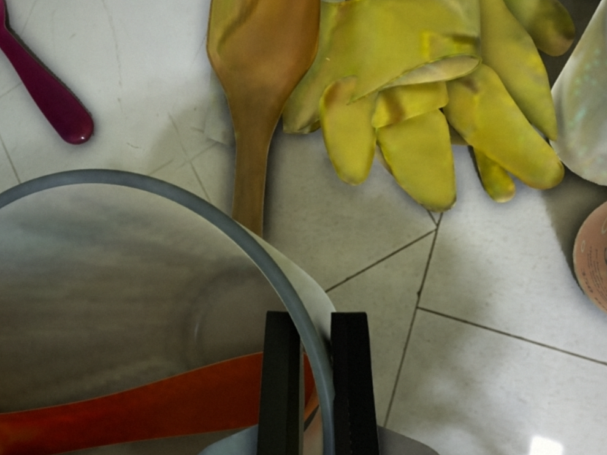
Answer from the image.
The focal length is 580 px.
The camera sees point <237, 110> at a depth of 0.331 m.
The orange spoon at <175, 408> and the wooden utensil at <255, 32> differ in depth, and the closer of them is the orange spoon.
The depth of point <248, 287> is 0.205 m.
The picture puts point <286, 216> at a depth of 0.336 m.
